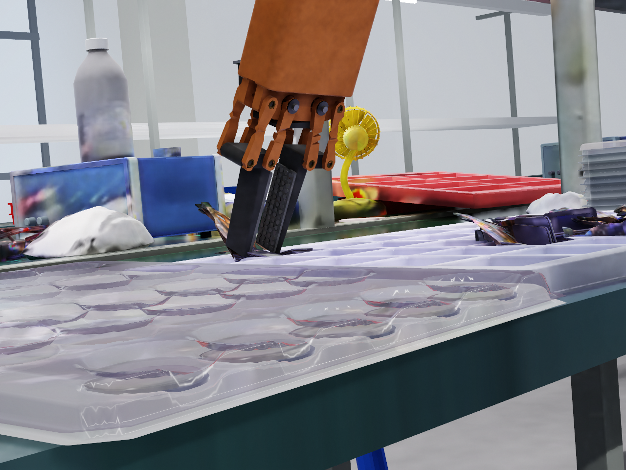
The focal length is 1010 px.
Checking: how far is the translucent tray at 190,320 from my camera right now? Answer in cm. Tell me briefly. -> The translucent tray at 190,320 sits about 36.5 cm away.
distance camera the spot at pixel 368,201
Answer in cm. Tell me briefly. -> I'd say 160.7 cm.
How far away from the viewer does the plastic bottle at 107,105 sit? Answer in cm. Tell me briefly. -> The plastic bottle at 107,105 sits about 138.4 cm away.
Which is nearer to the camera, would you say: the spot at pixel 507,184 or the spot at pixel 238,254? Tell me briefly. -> The spot at pixel 238,254 is in front.
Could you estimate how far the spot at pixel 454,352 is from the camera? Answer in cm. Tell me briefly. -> About 38.7 cm.
